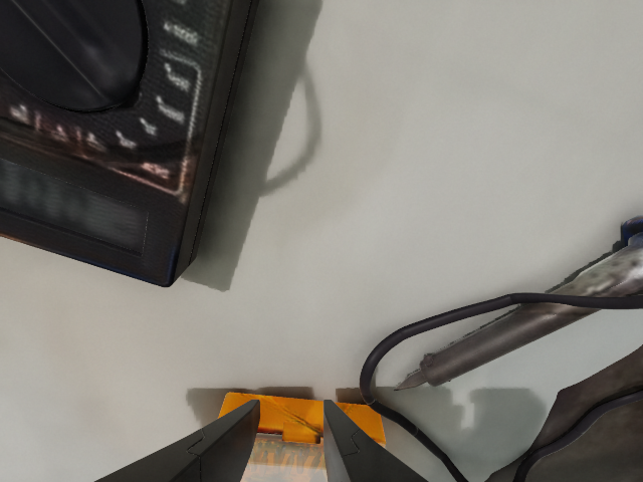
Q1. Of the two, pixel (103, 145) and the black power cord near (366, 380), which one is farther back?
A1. black power cord near (366, 380)

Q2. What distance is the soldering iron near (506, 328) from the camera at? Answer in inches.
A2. 4.2

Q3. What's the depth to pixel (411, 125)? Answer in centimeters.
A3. 8.5

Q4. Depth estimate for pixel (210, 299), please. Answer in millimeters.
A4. 115

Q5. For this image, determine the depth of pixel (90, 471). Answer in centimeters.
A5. 17.7

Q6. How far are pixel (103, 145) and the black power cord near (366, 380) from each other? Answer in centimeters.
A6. 12.9

